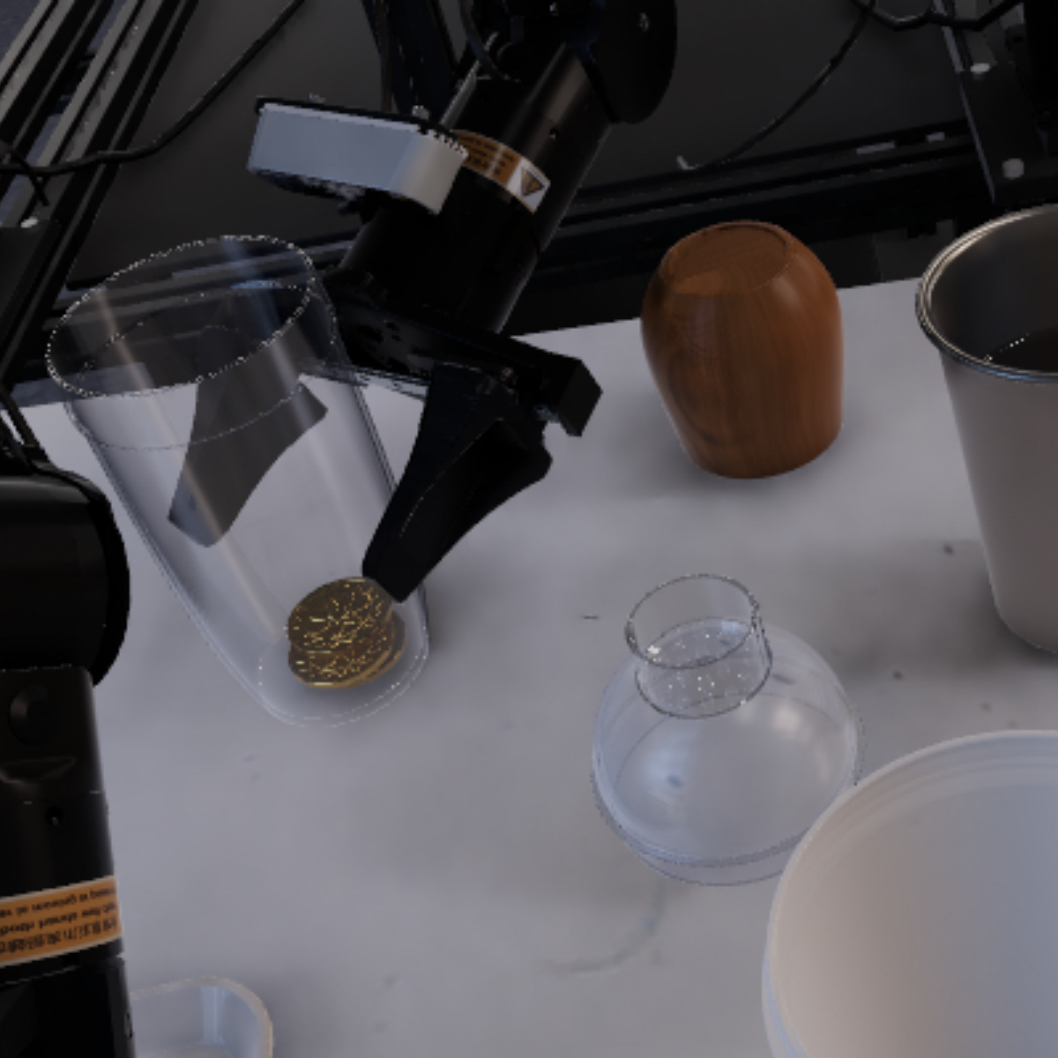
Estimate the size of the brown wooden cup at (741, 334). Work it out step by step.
Real size ~ 9.7 cm
Endpoints: (741, 222), (741, 478)
Size in pixels = 478 - 222 = 256 px
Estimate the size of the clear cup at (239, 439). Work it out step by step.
Real size ~ 16.9 cm
Endpoints: (148, 257), (375, 711)
Size in pixels = sqrt((375 - 148)**2 + (711 - 257)**2) = 508 px
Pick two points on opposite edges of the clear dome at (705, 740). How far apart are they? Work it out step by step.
Real size ~ 8.0 cm
Endpoints: (620, 838), (797, 637)
Size in pixels = sqrt((797 - 620)**2 + (838 - 637)**2) = 268 px
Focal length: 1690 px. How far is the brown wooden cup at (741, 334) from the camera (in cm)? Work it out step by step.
Distance = focal length * real size / size in pixels = 1690 * 9.7 / 256 = 64.0 cm
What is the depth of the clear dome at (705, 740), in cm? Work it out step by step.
Distance = focal length * real size / size in pixels = 1690 * 8.0 / 268 = 50.4 cm
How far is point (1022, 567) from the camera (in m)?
0.527
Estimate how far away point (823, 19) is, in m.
0.975
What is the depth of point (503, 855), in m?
0.535
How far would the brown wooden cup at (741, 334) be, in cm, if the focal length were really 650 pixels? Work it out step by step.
Distance = focal length * real size / size in pixels = 650 * 9.7 / 256 = 24.6 cm
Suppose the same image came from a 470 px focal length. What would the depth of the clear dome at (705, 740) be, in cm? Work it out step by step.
Distance = focal length * real size / size in pixels = 470 * 8.0 / 268 = 14.0 cm
